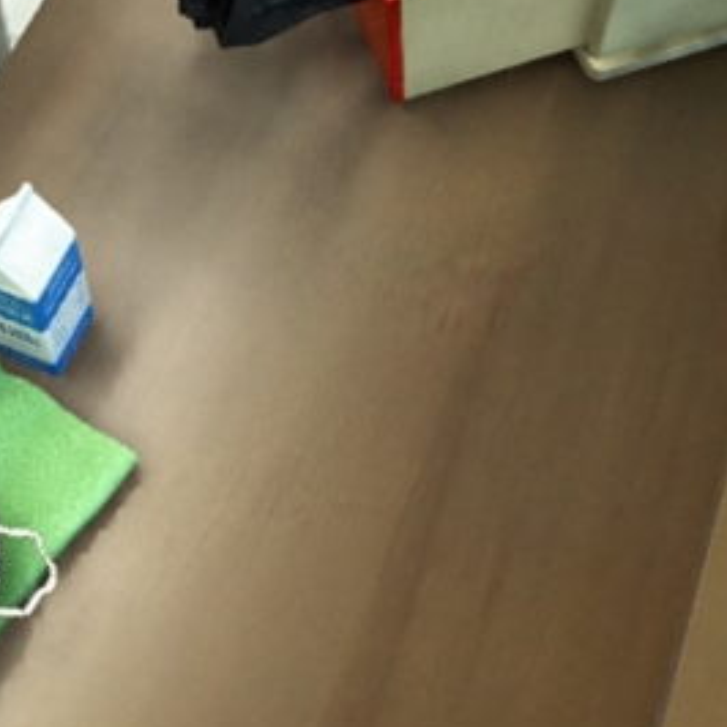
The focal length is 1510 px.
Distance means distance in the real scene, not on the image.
The direct distance between the spot at (225, 479) and the spot at (605, 490) works out to 18 cm.
As far as I can tell, the spot at (605, 490) is 71 cm from the camera.
Depth comparison of the spot at (220, 140) and the spot at (271, 608): the farther is the spot at (220, 140).
The depth of the spot at (88, 332) is 73 cm.
In this image, the depth of the spot at (233, 261) is roughly 75 cm.
The camera is separated from the spot at (97, 168) by 77 cm.
Relative to the camera, the spot at (225, 479) sits at a depth of 70 cm.
